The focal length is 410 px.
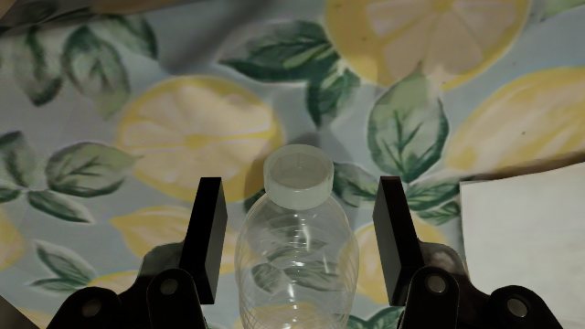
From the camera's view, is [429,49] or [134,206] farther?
[134,206]

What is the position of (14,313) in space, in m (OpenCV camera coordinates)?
(-1.014, 0.545, 1.493)

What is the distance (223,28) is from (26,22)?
0.085 meters

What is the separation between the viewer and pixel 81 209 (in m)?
0.225

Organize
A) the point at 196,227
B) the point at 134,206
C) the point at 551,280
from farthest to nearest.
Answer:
the point at 551,280 > the point at 134,206 > the point at 196,227

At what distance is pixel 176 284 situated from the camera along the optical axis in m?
0.106

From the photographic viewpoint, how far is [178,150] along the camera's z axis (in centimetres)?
19.7

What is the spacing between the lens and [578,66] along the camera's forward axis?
0.548 ft

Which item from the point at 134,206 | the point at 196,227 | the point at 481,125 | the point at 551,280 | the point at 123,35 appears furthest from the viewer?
the point at 551,280

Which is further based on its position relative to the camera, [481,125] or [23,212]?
[23,212]

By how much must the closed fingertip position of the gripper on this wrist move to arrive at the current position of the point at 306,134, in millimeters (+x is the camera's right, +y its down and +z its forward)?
(4, -23, 40)

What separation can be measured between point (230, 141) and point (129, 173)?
5.7 cm

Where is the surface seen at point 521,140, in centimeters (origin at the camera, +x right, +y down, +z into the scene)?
(10.7, -1.1, 19.2)

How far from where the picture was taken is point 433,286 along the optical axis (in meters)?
0.105

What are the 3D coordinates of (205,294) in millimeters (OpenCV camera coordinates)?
(-26, 39, 124)

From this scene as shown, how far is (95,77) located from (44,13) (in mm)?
37

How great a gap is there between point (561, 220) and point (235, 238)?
0.575 feet

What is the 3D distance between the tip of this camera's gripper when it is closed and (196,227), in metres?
0.042

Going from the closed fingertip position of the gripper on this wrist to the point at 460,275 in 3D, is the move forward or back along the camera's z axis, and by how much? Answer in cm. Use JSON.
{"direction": "back", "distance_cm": 3.6}

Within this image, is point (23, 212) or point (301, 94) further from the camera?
point (23, 212)

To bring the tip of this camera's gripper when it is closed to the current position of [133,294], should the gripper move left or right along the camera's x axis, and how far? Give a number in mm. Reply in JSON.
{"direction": "left", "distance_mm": 46}

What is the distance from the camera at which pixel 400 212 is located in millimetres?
128

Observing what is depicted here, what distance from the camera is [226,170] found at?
0.673 ft

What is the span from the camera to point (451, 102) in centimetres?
17.9

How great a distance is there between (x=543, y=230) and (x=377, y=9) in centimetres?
15.5

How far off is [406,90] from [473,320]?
10.0 centimetres

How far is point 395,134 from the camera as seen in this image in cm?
19.0
